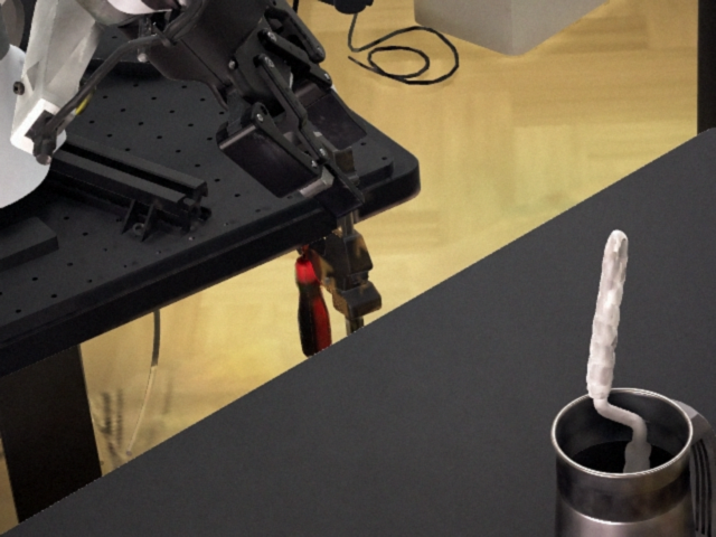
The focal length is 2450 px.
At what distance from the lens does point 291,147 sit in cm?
132.8

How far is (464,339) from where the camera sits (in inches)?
74.76

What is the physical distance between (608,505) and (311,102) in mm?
288

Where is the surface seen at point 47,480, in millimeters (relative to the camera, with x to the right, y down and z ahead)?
(-249, 170, 1962)

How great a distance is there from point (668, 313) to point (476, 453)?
222 mm

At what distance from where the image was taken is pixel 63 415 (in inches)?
76.43

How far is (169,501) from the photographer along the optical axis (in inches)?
69.49

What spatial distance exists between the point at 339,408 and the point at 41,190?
309 mm

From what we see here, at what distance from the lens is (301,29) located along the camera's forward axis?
1.415 m

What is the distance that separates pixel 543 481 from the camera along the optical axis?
174.9cm

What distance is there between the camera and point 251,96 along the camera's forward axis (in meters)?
1.328

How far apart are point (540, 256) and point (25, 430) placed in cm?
43.6

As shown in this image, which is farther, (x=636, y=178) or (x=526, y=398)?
(x=636, y=178)

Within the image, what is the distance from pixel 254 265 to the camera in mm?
1898

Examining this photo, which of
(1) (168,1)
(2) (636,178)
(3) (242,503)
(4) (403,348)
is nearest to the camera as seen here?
(1) (168,1)

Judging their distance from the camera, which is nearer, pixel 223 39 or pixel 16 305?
pixel 223 39

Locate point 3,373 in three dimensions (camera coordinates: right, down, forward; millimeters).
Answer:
(-260, 77, 1801)

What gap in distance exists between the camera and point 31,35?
137.8cm

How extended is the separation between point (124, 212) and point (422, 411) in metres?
0.282

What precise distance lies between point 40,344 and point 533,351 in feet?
1.231

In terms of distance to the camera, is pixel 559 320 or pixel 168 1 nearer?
pixel 168 1

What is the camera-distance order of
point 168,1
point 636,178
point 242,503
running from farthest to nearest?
point 636,178
point 242,503
point 168,1

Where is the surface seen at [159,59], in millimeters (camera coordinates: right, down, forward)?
(-108, -113, 1326)
